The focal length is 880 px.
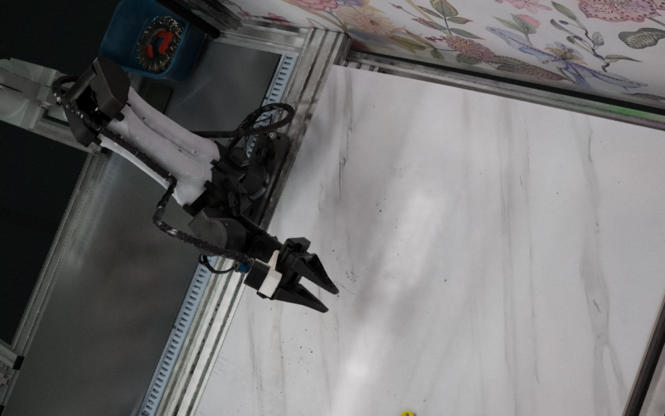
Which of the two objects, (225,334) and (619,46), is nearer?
(619,46)

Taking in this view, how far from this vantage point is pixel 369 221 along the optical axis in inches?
58.29

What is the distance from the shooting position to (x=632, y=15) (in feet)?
3.412

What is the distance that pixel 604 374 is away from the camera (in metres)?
1.195

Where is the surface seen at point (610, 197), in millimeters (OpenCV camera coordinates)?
(397, -14, 1256)

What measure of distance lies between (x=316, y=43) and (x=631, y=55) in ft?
2.152

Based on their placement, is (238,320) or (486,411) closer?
(486,411)

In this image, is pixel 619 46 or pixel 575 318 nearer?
pixel 619 46

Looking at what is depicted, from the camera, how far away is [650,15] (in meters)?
1.019

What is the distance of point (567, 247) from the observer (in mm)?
1273

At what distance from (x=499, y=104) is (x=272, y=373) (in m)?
0.589

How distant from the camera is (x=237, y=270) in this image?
4.335 feet

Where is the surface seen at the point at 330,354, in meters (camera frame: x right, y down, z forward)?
(-0.004, 0.242, 1.453)

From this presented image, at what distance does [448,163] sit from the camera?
4.672ft

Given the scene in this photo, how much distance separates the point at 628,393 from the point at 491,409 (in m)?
0.198

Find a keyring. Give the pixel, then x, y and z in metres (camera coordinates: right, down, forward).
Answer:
(163, 50), at (-0.355, -0.331, 1.848)

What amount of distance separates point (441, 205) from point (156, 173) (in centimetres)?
45.1

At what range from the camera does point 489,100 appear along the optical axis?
141.2cm
